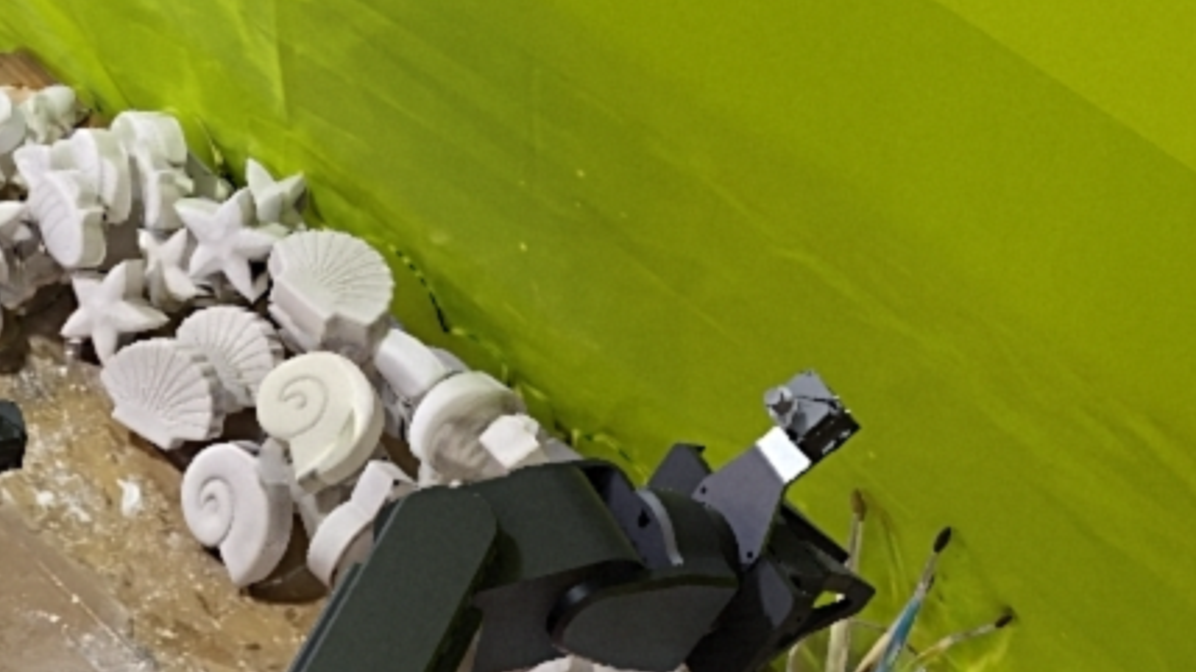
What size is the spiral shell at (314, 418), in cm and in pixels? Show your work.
Real span ≈ 6.1 cm
Edges: (277, 443), (370, 384)
Span in pixels = √((370 - 277)² + (443 - 384)²) = 110 px
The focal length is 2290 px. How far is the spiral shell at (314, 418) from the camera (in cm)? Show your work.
Distance from the camera = focal length × real span / span in pixels = 2290 × 6.1 / 110 = 127.0 cm
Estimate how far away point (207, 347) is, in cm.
132.0
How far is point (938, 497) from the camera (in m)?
1.059
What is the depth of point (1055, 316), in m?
0.897
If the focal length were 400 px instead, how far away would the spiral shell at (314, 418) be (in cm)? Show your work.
Distance from the camera = focal length × real span / span in pixels = 400 × 6.1 / 110 = 22.2 cm
